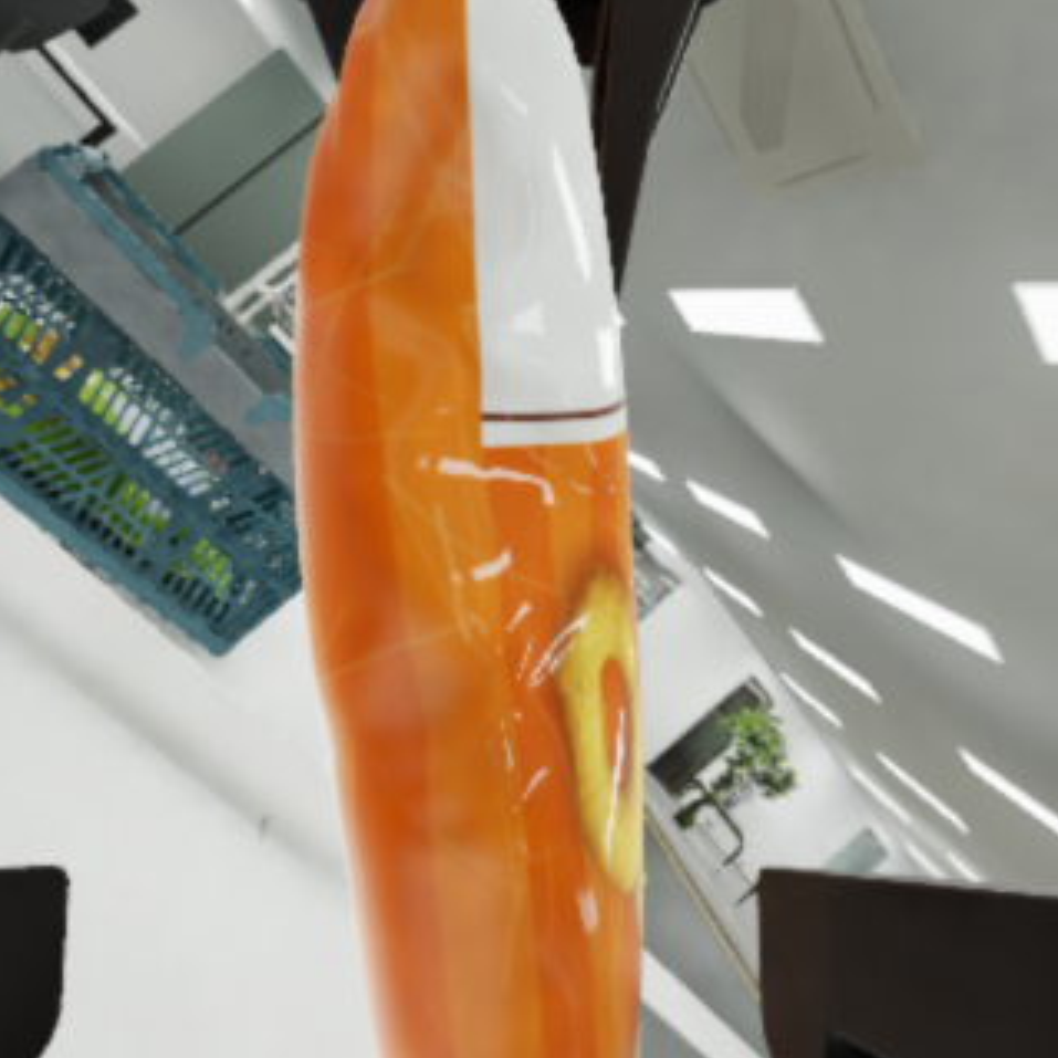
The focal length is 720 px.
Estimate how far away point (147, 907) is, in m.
0.302
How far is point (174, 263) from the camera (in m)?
0.577
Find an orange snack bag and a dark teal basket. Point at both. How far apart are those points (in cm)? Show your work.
Orange snack bag: pixel (525, 777), depth ≈ 6.8 cm
Dark teal basket: pixel (104, 223), depth ≈ 38.6 cm
Difference in the image plane ≈ 28.1 cm
Depth difference = 38.6 − 6.8 = 31.8 cm
Total distance = √(difference in the image plane² + depth difference²) = √(28.1² + 31.8²) = 42.4 cm
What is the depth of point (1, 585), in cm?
34.8
